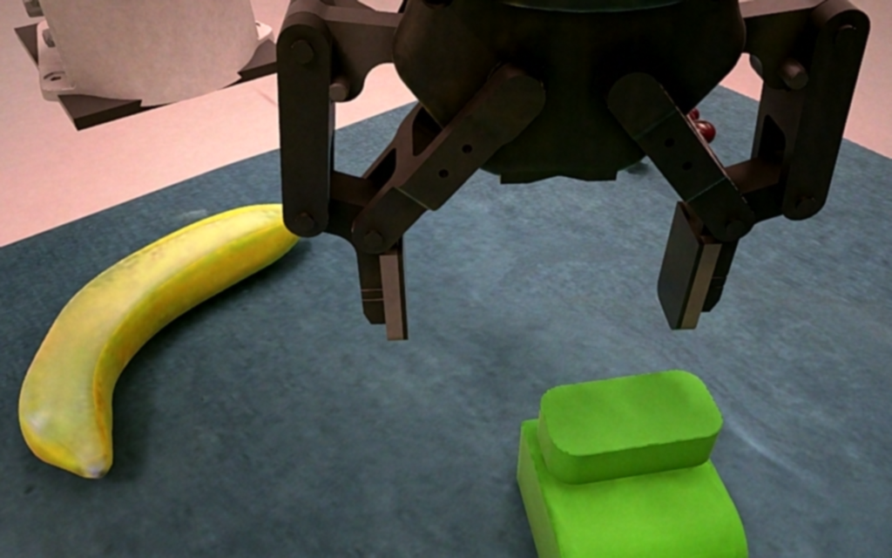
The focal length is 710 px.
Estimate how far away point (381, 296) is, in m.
0.218
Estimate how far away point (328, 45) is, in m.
0.161
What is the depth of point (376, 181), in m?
0.208
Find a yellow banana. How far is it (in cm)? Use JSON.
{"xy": [65, 417], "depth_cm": 27.6}
